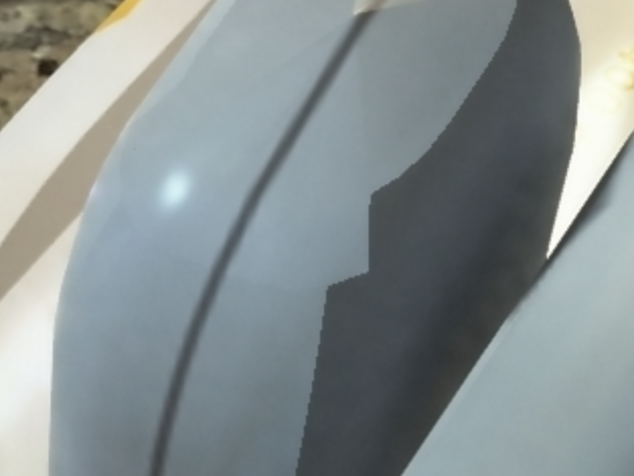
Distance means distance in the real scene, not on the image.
what is distance between the point at (x=377, y=357) and the point at (x=302, y=438)
11 millimetres.
Give me the range from the camera to the point at (x=624, y=156).
A. 562 millimetres B. 303 millimetres C. 1933 millimetres D. 1042 millimetres
A.
Straight-line distance, the point at (x=535, y=175) to the point at (x=505, y=13)?
17 millimetres.
Guess how far the point at (x=317, y=49) is from the lens.
A. 1213 millimetres B. 552 millimetres
B.
Range to the point at (x=535, y=175)?
A. 271 millimetres B. 566 millimetres C. 1181 millimetres
B.
Can you measure the point at (x=317, y=49) to the point at (x=624, y=156)?
A. 33 millimetres B. 139 millimetres C. 68 millimetres
A.
